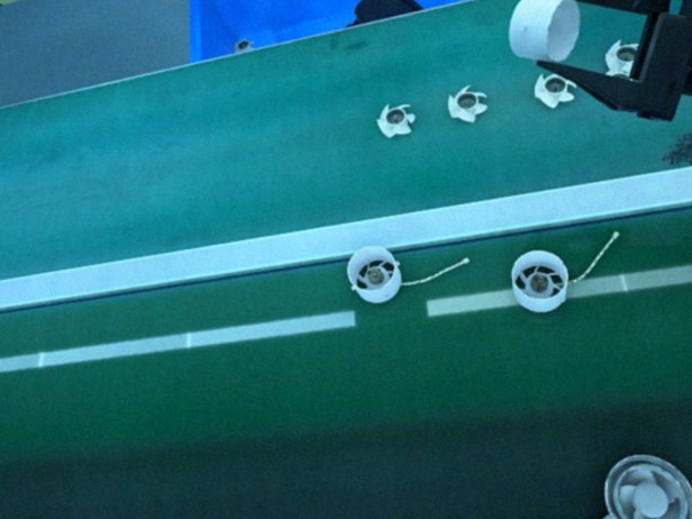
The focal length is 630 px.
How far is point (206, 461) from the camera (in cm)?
62.4
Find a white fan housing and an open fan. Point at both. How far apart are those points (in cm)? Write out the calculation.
White fan housing: pixel (542, 38), depth ≈ 48.4 cm
Open fan: pixel (646, 490), depth ≈ 49.3 cm
Gap across the image ≈ 36.0 cm
Depth gap = 49.3 − 48.4 = 0.9 cm
Distance = √(gap across the image² + depth gap²) = √(36.0² + 0.9²) = 36.0 cm
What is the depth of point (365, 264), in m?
0.682
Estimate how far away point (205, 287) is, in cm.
72.3
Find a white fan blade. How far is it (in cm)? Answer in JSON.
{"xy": [388, 119], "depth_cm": 75.0}
